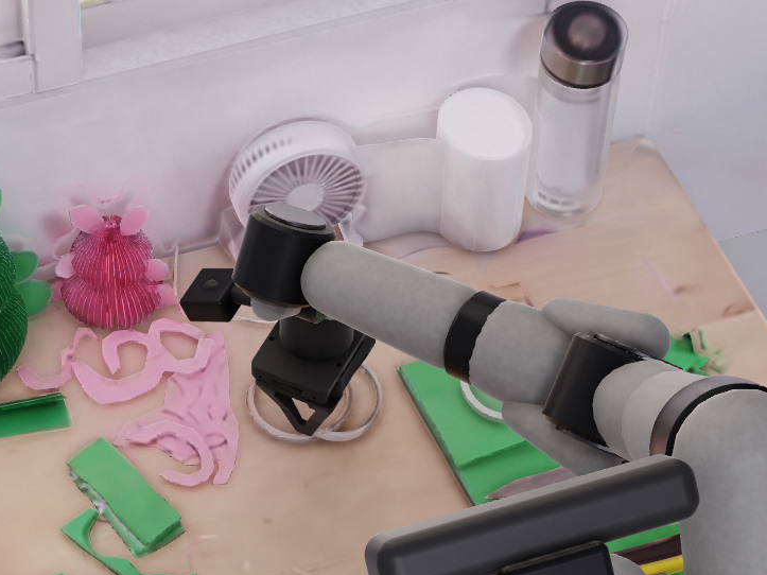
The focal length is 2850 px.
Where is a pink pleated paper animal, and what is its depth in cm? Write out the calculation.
Location: (135, 286)
Opposite edges: (51, 286), (152, 248)
Span in pixels = sqrt((152 - 51)^2 + (286 - 248)^2) = 108 px
Real span: about 9.3 cm
Depth = focal length * real span / span in pixels = 2850 * 9.3 / 108 = 245.4 cm
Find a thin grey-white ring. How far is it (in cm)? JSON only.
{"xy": [373, 417], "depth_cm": 229.4}
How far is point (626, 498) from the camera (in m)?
1.49
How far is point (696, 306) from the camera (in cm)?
238.4
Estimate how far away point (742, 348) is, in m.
2.35
